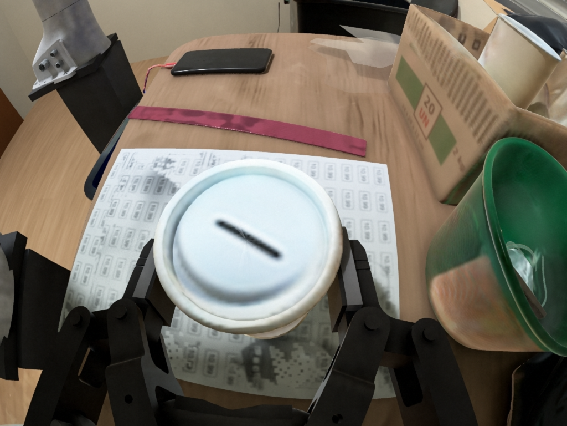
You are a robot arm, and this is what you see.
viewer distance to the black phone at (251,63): 32.6 centimetres
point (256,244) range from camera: 8.9 centimetres
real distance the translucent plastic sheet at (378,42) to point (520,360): 47.5 centimetres
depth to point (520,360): 14.8 centimetres
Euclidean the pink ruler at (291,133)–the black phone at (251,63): 15.1 centimetres
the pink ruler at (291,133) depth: 26.5 centimetres
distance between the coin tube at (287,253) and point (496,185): 20.8 centimetres
